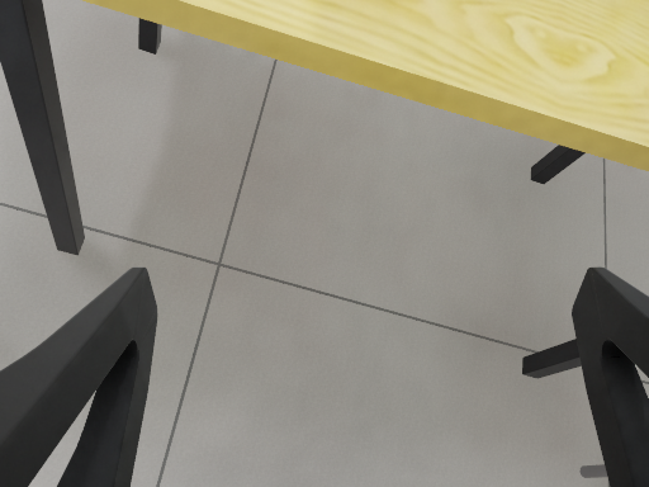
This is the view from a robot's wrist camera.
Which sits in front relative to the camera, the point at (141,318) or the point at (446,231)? point at (141,318)
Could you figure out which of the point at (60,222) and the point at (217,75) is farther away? point at (217,75)
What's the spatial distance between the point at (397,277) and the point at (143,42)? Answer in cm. 66.4
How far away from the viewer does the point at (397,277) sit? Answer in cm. 117.8
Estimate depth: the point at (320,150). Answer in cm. 123.4
